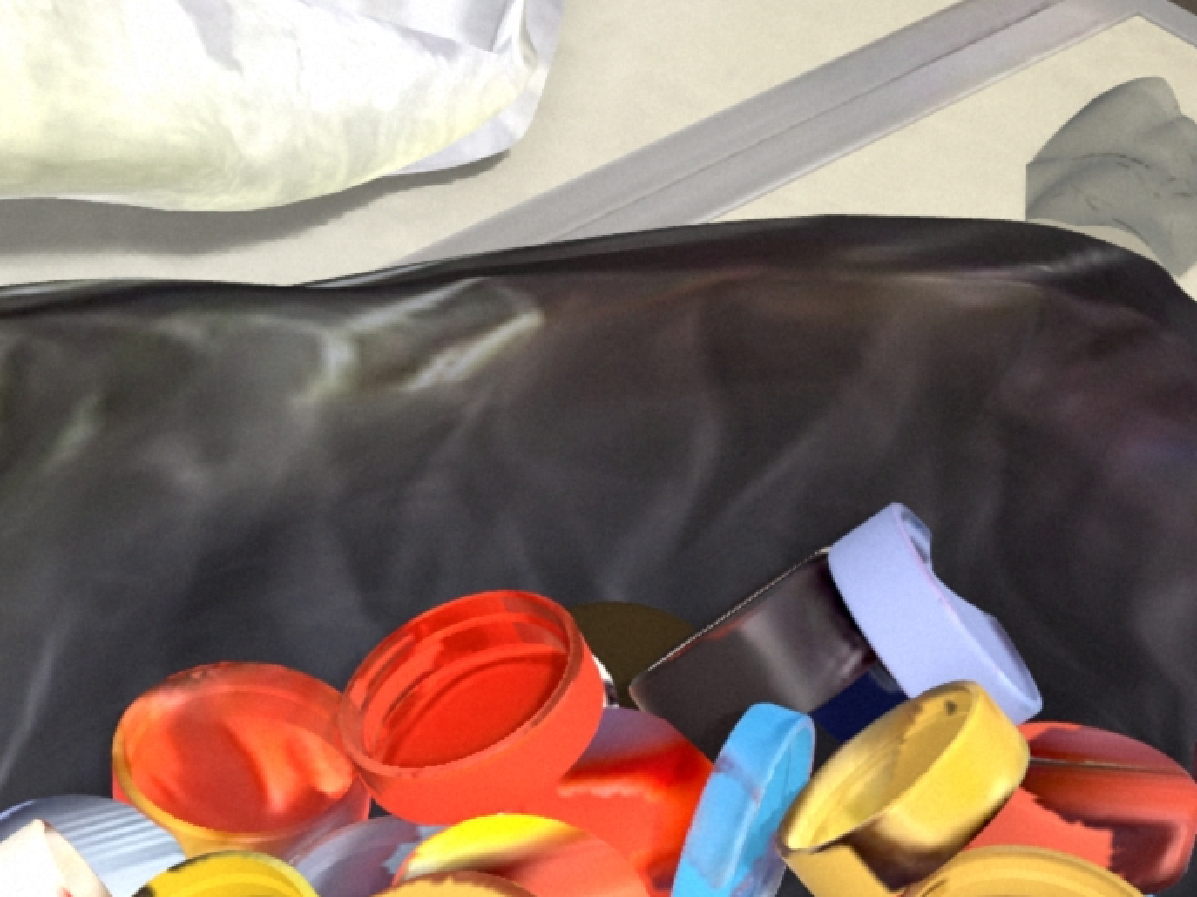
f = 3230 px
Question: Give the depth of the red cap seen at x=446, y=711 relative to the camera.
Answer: 34.4 cm.

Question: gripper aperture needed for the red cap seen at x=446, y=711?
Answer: 2.7 cm.

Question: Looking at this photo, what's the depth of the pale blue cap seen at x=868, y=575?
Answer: 33.2 cm.

